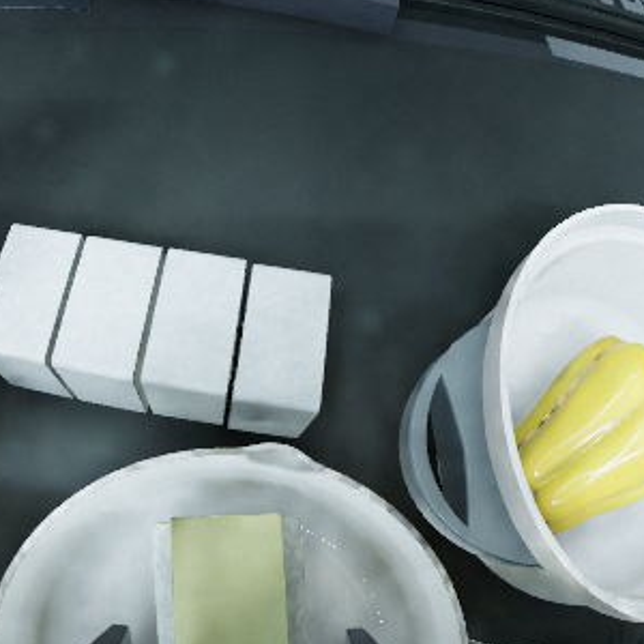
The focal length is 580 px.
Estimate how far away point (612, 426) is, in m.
0.129
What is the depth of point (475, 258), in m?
0.202
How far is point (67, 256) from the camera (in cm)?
14.7
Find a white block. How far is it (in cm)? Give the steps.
Pixel: (183, 333)
Edges: (150, 328), (236, 342)
Size in the image = sqrt((236 - 150)^2 + (342 - 328)^2) = 87 px
Actual size: about 2.1 cm
Depth = focal length * actual size / size in the image = 580 * 2.1 / 87 = 14.0 cm
